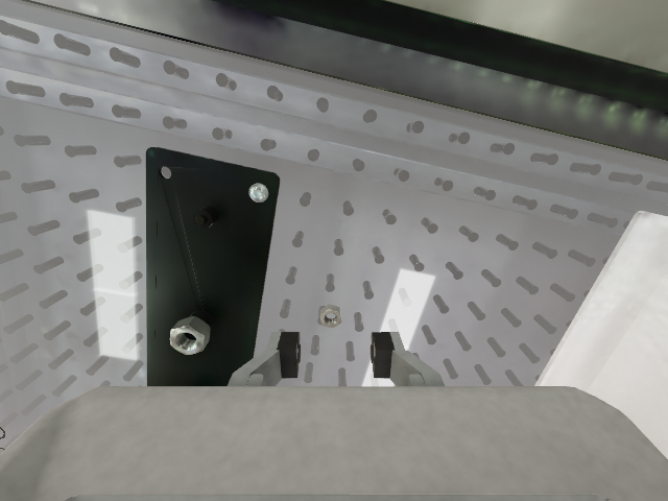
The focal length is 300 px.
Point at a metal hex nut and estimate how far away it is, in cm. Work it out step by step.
Position in the image: (185, 325)
Edges: (189, 317), (189, 354)
Apparent size = 354 - 317 = 37 px
True size ≈ 2.2 cm
Depth = focal length · true size / apparent size = 300 · 2.2 / 37 = 17.8 cm
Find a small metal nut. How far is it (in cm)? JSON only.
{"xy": [328, 310], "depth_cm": 18.4}
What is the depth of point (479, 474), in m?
0.084
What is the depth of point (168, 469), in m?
0.085
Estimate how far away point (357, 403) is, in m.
0.105
